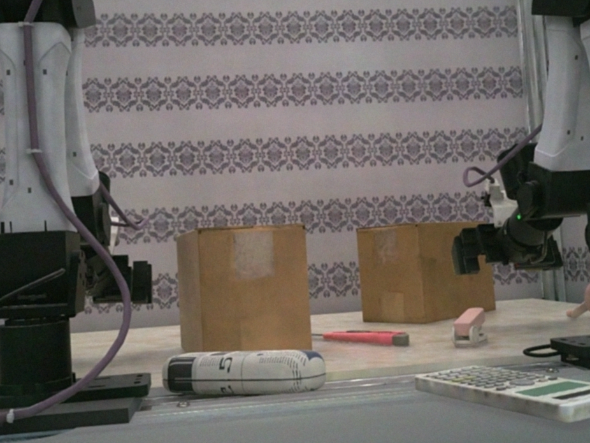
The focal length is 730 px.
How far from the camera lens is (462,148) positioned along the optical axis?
156.4 cm

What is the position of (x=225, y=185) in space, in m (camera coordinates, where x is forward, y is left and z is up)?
(1.486, 0.143, 0.074)

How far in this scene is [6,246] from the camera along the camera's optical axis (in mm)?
648

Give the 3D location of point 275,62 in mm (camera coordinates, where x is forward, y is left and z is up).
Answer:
(1517, 41, 333)

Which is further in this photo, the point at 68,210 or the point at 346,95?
the point at 346,95

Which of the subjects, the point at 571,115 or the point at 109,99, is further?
the point at 109,99

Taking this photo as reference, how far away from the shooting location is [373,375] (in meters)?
0.793

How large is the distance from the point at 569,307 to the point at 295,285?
26.04 inches

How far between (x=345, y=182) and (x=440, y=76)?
0.314 m

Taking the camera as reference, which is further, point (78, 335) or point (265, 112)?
point (265, 112)

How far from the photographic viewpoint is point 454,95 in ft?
5.147

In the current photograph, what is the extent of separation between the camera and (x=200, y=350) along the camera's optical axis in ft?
2.874

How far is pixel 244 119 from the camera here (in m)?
1.501

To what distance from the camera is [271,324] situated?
878 millimetres

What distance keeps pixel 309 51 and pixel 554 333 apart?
0.809 metres

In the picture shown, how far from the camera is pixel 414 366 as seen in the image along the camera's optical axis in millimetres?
801

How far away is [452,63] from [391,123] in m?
0.191
